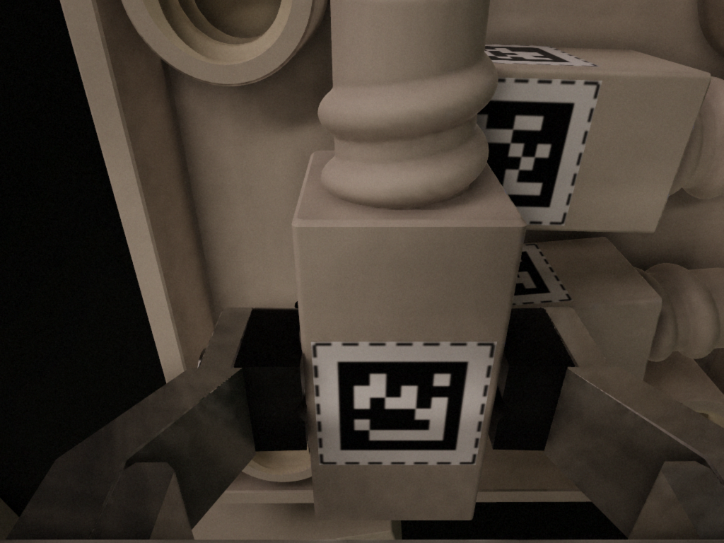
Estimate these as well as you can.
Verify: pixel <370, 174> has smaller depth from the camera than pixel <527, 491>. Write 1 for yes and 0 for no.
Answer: 1
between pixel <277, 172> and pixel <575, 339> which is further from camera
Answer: Pixel <277, 172> lies farther out.
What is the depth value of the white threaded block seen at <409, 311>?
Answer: Roughly 0.070 m.
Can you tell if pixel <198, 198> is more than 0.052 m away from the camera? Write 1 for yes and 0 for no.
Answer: 1
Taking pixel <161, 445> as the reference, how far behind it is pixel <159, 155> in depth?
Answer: Pixel <159, 155> sits 0.048 m further back.
